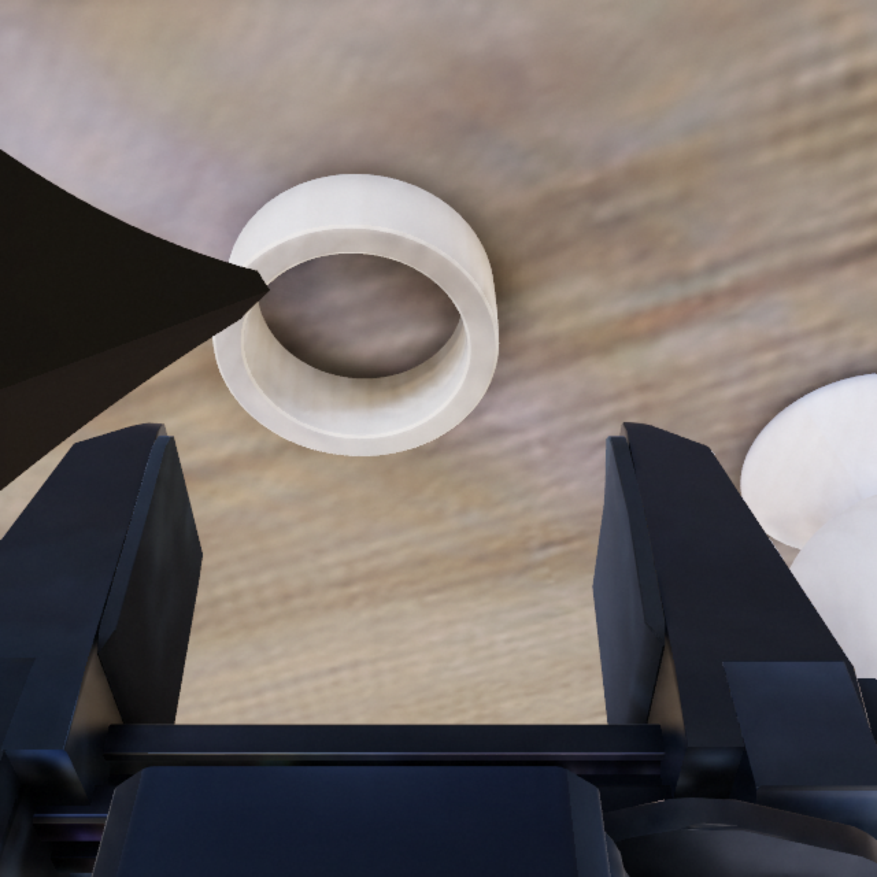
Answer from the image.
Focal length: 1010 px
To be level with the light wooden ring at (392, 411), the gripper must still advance 3.4 cm.
